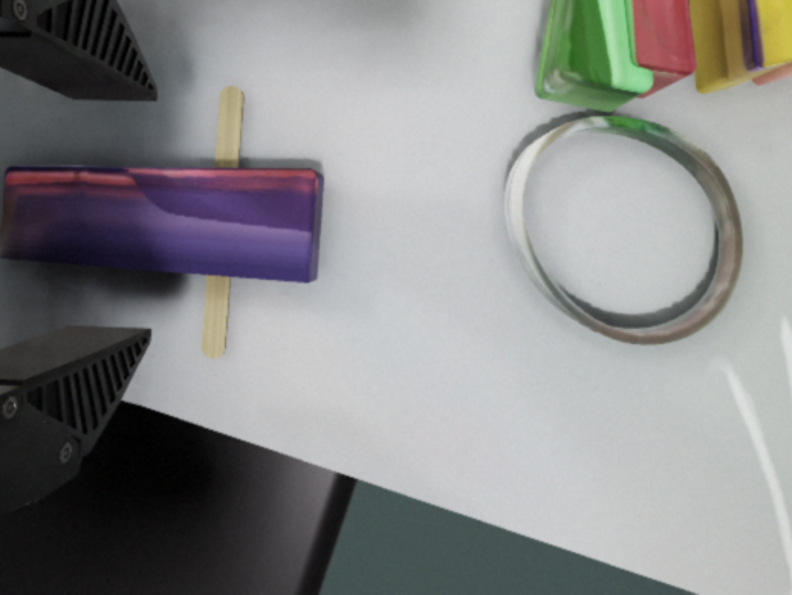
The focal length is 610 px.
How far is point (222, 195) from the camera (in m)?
0.224
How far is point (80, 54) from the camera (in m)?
0.147
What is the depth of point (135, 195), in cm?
22.7
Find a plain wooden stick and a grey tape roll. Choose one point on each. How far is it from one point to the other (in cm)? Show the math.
Plain wooden stick: at (214, 297), depth ≈ 24.4 cm
Grey tape roll: at (664, 139), depth ≈ 22.5 cm
Difference across the image ≈ 18.2 cm
Depth difference = 24.4 − 22.5 = 1.9 cm
Total distance = √(difference across the image² + depth difference²) = √(18.2² + 1.9²) = 18.3 cm
